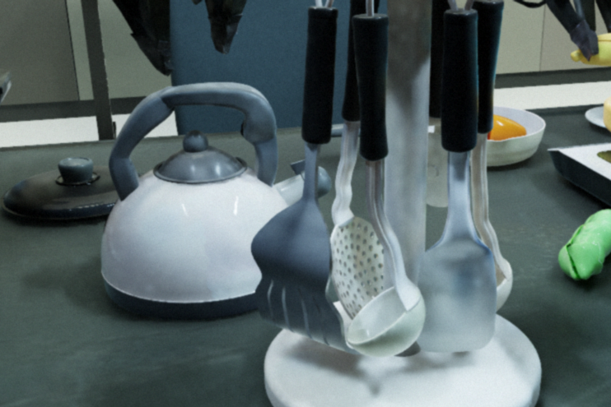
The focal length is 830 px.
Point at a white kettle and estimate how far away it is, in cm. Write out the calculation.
Pixel: (193, 240)
Opposite edges: (192, 319), (214, 82)
Apparent size = sqrt((214 - 192)^2 + (319 - 82)^2) = 238 px
Physical size ≈ 13.8 cm
Depth = focal length * physical size / apparent size = 830 * 13.8 / 238 = 48.1 cm
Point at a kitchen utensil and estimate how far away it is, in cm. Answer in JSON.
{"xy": [400, 330], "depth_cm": 36.0}
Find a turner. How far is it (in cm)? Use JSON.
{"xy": [450, 271], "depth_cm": 37.9}
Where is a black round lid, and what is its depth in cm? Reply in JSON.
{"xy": [65, 192], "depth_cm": 63.8}
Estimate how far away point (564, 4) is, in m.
0.797
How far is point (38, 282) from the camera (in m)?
0.528
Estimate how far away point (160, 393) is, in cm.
41.2
